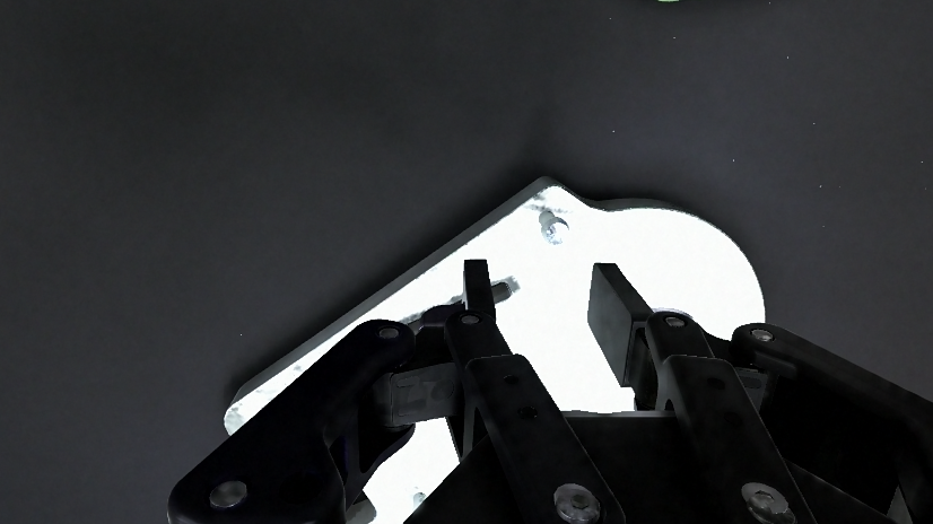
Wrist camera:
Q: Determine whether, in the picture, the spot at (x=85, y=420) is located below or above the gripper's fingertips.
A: Below
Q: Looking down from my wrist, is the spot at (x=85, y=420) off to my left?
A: Yes
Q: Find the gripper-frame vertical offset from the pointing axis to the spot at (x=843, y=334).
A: 82 millimetres down
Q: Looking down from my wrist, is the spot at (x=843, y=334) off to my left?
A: No
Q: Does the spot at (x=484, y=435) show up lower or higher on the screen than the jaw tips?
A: Lower
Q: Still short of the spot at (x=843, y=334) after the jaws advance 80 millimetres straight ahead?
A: Yes
